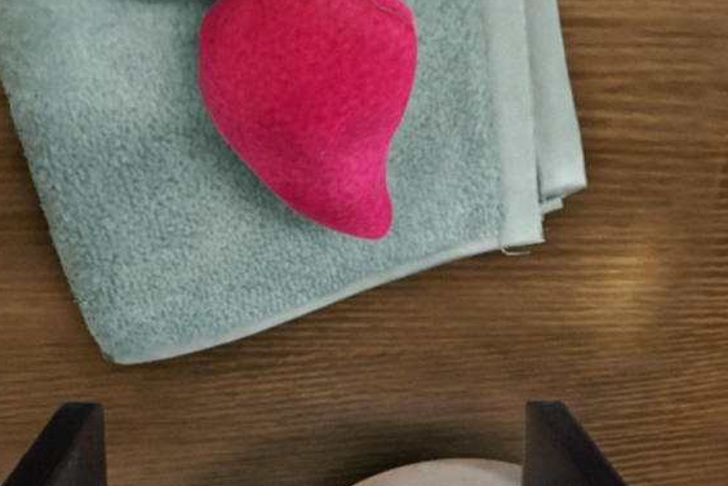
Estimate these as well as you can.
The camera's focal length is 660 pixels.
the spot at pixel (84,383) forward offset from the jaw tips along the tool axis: 9.1 cm
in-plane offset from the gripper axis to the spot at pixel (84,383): left by 7.9 cm, down by 4.0 cm
